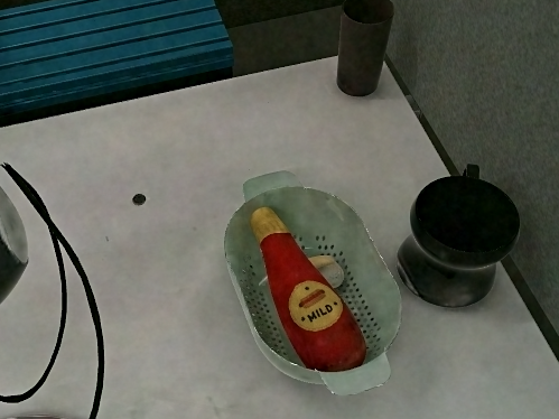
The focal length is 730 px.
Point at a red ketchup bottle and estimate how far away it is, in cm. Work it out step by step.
Location: (323, 313)
Endpoints: (279, 318), (334, 290)
Span in the image = √((334 - 279)² + (318 - 290)²) = 62 px
Physical span ≈ 7.3 cm
Distance = focal length × physical span / span in the image = 730 × 7.3 / 62 = 86.0 cm
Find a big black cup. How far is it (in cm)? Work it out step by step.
Location: (444, 264)
Endpoints: (422, 300), (486, 181)
Span in the image = √((486 - 422)² + (300 - 181)²) = 135 px
Physical span ≈ 17.0 cm
Distance = focal length × physical span / span in the image = 730 × 17.0 / 135 = 91.9 cm
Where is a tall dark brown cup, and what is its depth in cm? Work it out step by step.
Location: (375, 21)
Endpoints: (339, 43), (386, 46)
Span in the image = √((386 - 339)² + (46 - 43)²) = 47 px
Physical span ≈ 7.0 cm
Distance = focal length × physical span / span in the image = 730 × 7.0 / 47 = 108.7 cm
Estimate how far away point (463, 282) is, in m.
0.90
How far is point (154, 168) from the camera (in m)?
1.09
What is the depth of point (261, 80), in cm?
119.7
